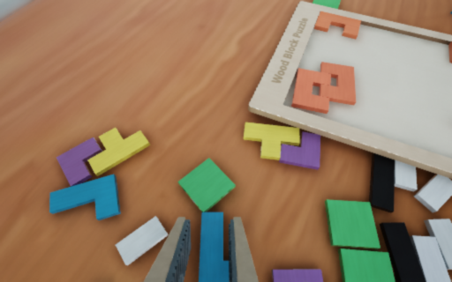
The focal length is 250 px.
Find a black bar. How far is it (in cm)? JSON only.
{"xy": [398, 254], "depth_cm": 15.7}
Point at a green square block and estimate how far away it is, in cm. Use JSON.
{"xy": [214, 184], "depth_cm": 18.1}
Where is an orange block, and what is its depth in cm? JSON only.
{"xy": [302, 91], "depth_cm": 21.8}
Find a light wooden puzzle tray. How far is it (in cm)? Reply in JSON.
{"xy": [380, 122], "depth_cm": 20.6}
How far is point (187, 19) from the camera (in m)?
0.289
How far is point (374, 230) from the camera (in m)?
0.165
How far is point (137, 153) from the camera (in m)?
0.200
